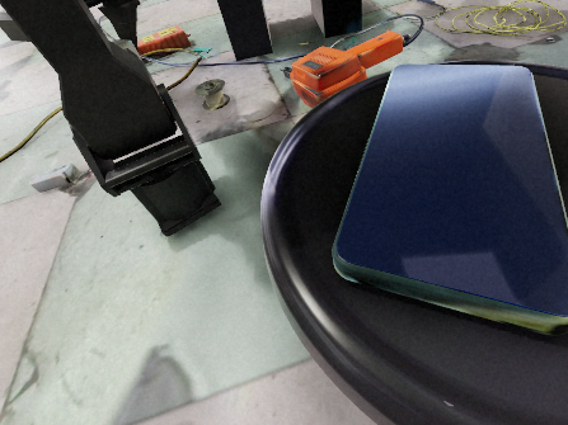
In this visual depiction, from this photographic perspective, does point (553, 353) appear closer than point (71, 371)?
Yes

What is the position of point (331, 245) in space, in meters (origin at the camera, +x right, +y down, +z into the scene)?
(0.022, 0.014, 0.137)

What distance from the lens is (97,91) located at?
22.5 cm

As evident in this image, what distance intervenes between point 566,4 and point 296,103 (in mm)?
521

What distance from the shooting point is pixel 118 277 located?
0.303m

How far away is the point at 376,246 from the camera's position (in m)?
0.114

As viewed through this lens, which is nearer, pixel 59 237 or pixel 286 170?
pixel 286 170

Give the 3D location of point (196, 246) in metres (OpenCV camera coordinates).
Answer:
(-0.086, 0.032, 0.306)

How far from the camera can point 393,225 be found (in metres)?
0.118

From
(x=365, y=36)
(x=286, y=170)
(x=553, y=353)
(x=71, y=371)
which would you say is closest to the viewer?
(x=553, y=353)

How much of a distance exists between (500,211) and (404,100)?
87 mm

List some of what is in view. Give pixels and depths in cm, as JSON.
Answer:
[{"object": "dark blue phone", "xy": [451, 239], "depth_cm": 10.9}, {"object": "orange soldering gun", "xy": [332, 72], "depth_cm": 33.9}, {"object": "grey spool", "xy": [212, 94], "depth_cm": 45.3}]

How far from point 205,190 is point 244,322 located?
14.4 cm

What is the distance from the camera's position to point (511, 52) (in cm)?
40.7

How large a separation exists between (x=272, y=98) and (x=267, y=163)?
15.3cm

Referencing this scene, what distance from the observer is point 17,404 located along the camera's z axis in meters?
0.250

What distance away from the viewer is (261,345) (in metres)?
0.236

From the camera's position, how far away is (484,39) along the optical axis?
0.443 m
